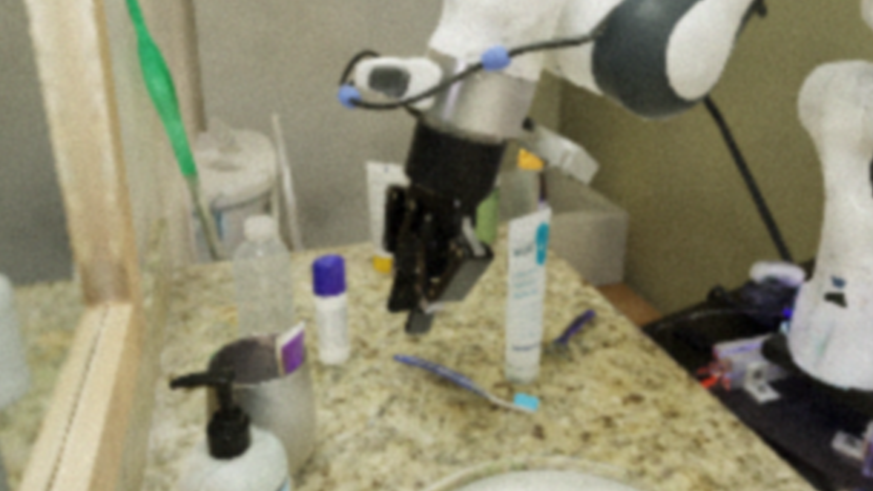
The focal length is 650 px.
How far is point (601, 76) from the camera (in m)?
0.465
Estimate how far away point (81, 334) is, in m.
0.465
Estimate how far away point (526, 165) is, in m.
0.896
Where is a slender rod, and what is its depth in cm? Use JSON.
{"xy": [165, 104], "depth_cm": 86.1}
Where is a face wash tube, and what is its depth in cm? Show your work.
Location: (529, 254)
Opposite edges: (519, 367), (530, 216)
Size in pixels = √((530 − 519)² + (367 − 216)²) = 151 px
True size ≈ 16.8 cm
Distance from the camera = focal length × true size ÷ size in pixels = 650 × 16.8 ÷ 151 = 72.3 cm
